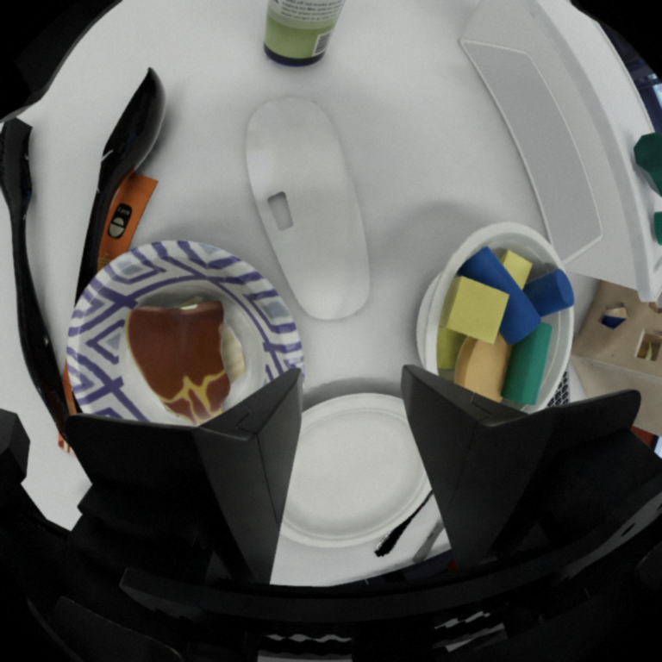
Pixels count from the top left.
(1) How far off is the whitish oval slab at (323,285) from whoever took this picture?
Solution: By my estimate, the whitish oval slab at (323,285) is 0.197 metres from the camera.
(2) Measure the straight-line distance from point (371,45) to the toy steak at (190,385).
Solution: Taking depth into account, point (371,45) and the toy steak at (190,385) are 0.311 metres apart.
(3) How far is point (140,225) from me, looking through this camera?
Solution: The z-distance from the camera to point (140,225) is 0.164 metres.
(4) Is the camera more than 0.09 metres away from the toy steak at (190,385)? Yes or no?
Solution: Yes.
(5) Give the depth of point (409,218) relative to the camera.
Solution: From the viewpoint of this photo, point (409,218) is 0.207 metres away.
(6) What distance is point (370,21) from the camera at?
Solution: The camera's distance to point (370,21) comes out to 0.172 metres.
